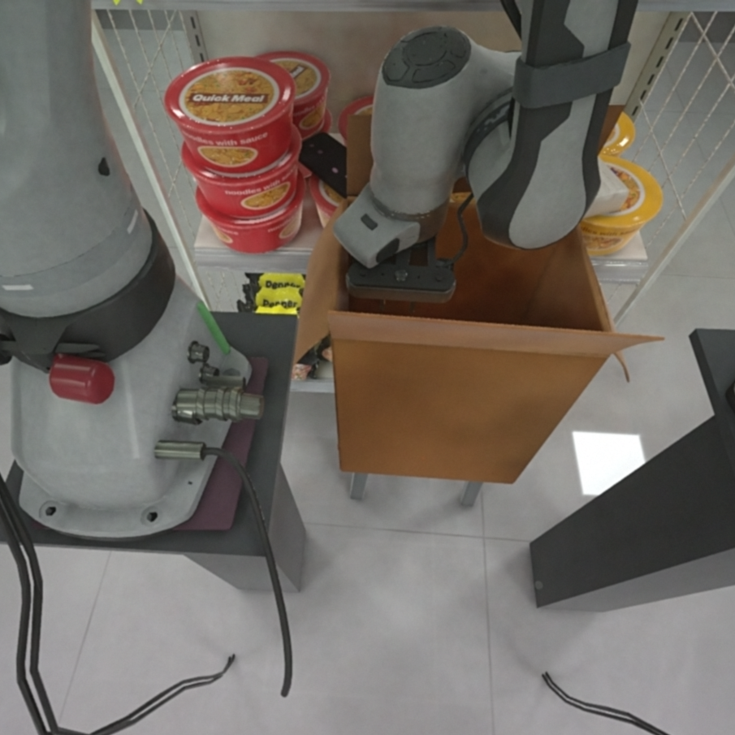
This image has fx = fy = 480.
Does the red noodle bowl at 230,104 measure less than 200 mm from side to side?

Yes.

